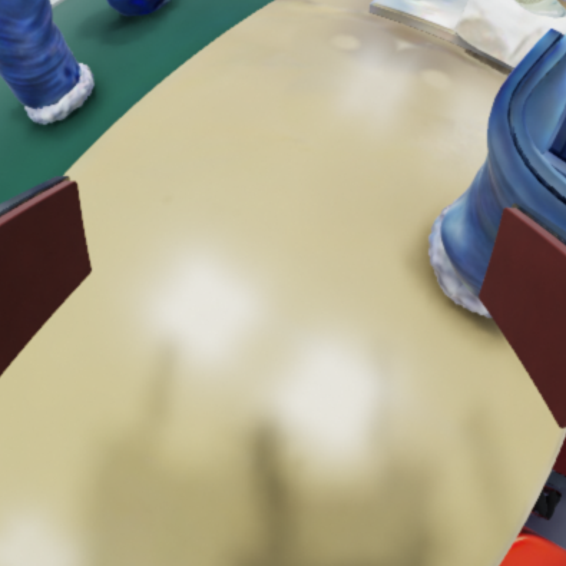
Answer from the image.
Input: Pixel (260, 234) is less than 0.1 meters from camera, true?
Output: No.
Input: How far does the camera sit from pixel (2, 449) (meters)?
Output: 0.167 meters.
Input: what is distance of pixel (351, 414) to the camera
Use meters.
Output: 0.173 meters.
